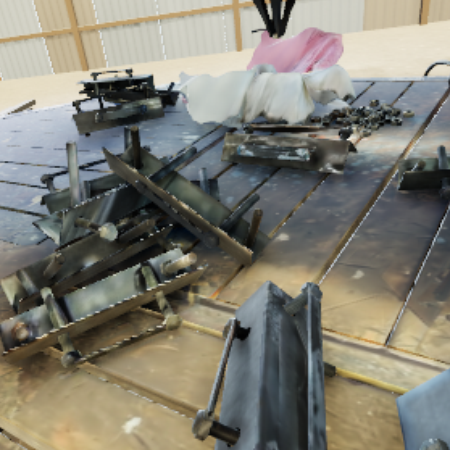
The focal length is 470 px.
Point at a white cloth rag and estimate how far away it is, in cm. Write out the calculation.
Position in the image: (239, 105)
Edge pixels: (180, 83), (346, 71)
Size in the image = √((346 - 180)² + (83 - 71)²) = 166 px
Actual size ≈ 24.4 cm
Depth = focal length · actual size / size in the image = 470 · 24.4 / 166 = 69.1 cm
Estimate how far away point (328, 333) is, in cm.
30.8
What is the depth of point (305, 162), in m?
0.522
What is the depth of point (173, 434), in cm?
26.0
